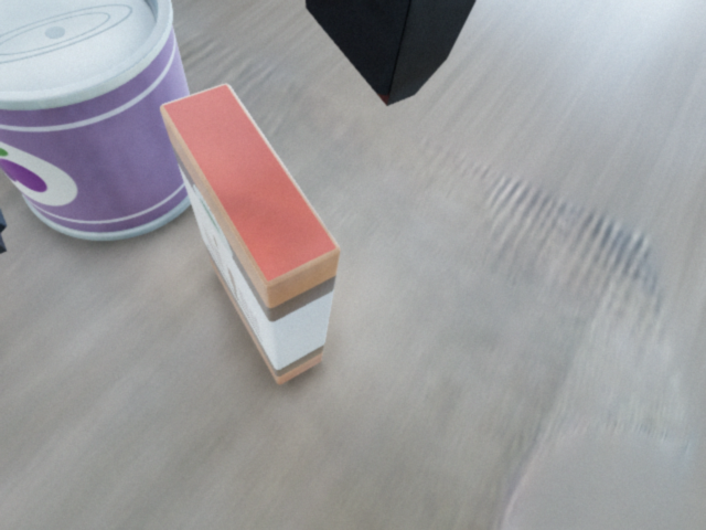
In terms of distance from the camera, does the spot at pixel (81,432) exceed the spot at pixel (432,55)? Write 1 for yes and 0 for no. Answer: 1
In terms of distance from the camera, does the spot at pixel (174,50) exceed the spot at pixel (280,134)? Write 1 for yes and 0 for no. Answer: 0
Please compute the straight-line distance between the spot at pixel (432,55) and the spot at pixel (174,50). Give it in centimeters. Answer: 9.3
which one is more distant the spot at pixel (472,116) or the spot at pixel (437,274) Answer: spot at pixel (472,116)
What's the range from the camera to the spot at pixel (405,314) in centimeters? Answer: 16.1
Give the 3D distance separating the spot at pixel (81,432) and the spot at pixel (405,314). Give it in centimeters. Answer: 10.2
